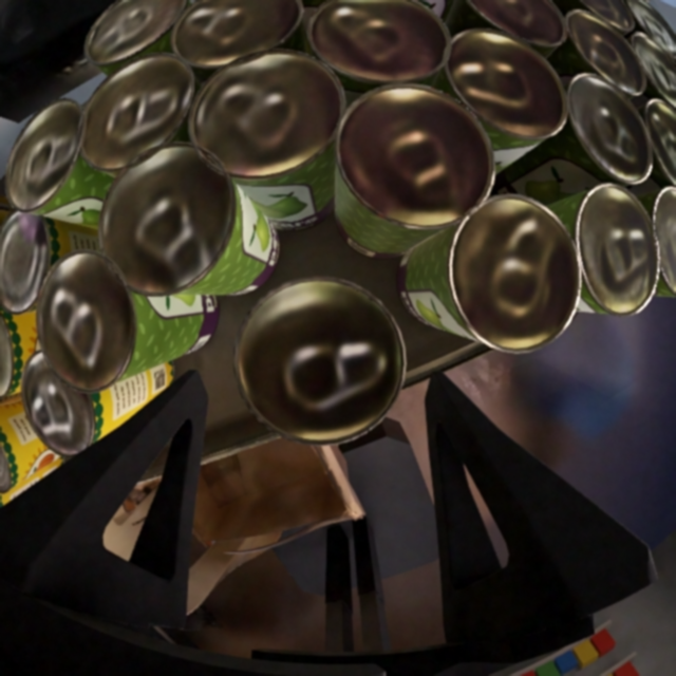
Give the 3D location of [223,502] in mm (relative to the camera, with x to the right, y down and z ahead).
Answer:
(-295, 422, 786)

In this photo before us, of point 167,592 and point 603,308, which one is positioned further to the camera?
point 603,308

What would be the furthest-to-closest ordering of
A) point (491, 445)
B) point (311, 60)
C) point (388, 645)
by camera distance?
point (388, 645), point (311, 60), point (491, 445)

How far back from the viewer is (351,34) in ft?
0.319

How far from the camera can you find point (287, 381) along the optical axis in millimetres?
113

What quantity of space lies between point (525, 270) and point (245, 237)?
4.09 inches

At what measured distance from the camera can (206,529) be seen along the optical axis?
0.684m

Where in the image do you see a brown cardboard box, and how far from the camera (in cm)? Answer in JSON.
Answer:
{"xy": [314, 487], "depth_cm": 74.0}

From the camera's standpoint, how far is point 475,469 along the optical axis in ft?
0.213

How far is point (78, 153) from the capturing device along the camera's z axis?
0.328 ft

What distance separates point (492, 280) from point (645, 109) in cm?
14.2

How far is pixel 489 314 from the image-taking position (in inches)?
4.36

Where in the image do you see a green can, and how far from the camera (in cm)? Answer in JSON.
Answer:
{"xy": [189, 242], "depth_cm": 10.7}

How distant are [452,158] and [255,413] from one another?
0.111m

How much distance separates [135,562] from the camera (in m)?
0.073

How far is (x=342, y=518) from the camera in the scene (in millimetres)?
605

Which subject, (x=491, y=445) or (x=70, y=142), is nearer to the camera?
(x=491, y=445)

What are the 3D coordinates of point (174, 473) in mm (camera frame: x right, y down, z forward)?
(-47, 39, 86)

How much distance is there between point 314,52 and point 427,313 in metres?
0.123
